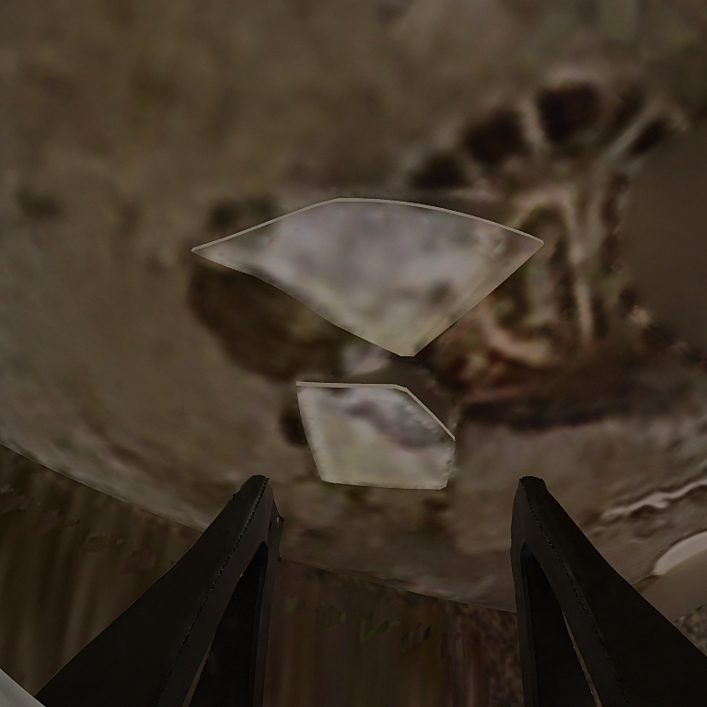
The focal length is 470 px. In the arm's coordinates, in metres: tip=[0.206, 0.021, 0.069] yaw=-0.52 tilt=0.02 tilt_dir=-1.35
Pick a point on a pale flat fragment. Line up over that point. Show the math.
Pale flat fragment: pixel (397, 434)
Where the gripper would land: (393, 459)
Offset right in the image ≈ 0.001 m
Offset up in the image ≈ 0.010 m
Image right, in the arm's axes = (cos(yaw), sin(yaw)) = (cos(-0.52), sin(-0.52)) = (0.868, -0.497)
Image up, in the arm's axes = (-sin(yaw), cos(yaw)) = (0.497, 0.868)
Move = offset right × image right + offset up × image up = 0.001 × (0.868, -0.497) + 0.010 × (0.497, 0.868) = (0.006, 0.008) m
Goal = tip + move = (0.206, 0.021) + (0.006, 0.008) = (0.212, 0.029) m
Distance to move = √(0.006² + 0.008²) = 0.010 m
Already lined up (within 0.02 m)? 0.010 < 0.02, so yes
